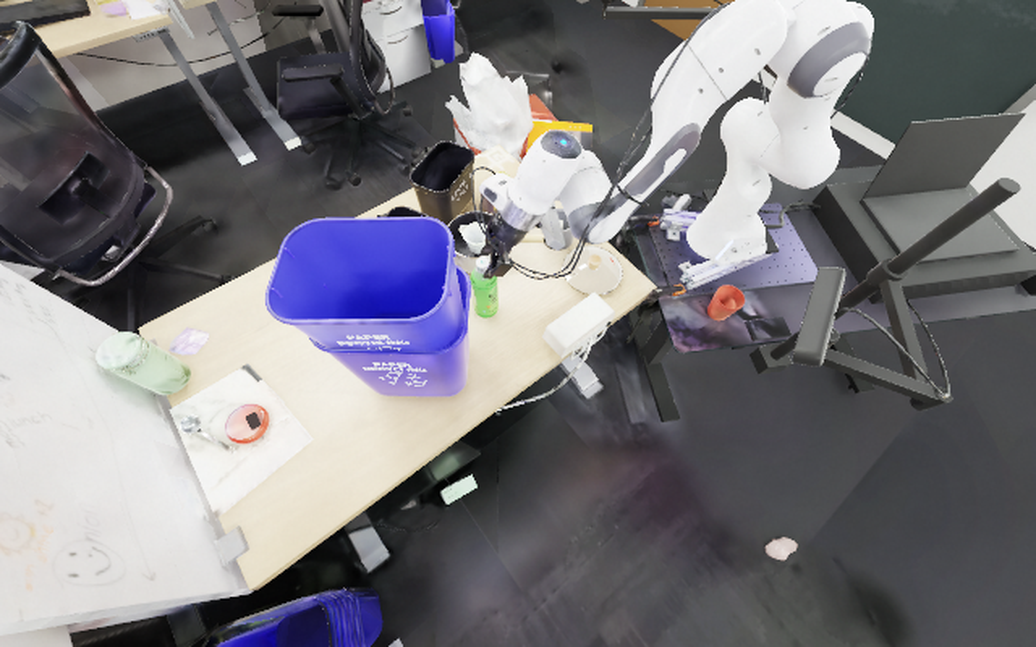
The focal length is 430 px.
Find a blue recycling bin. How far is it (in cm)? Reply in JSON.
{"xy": [376, 280], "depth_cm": 86.9}
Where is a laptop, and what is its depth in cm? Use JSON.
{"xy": [907, 180], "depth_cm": 123.0}
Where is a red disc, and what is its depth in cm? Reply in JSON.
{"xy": [238, 431], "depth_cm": 95.5}
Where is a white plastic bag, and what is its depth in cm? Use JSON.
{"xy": [486, 97], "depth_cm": 150.6}
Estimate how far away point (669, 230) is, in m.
1.29
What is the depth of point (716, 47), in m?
0.60
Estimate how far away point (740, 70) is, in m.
0.61
